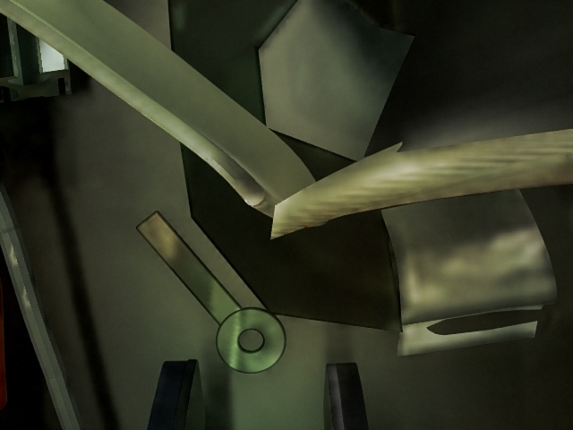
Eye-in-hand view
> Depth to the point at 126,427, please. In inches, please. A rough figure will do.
7 in.
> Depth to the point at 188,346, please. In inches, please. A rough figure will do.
7 in.
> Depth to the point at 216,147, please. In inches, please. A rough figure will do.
3 in.
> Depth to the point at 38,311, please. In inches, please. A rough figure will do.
5 in.
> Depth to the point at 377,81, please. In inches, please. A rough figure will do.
7 in.
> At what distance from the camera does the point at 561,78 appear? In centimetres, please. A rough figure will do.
4 cm.
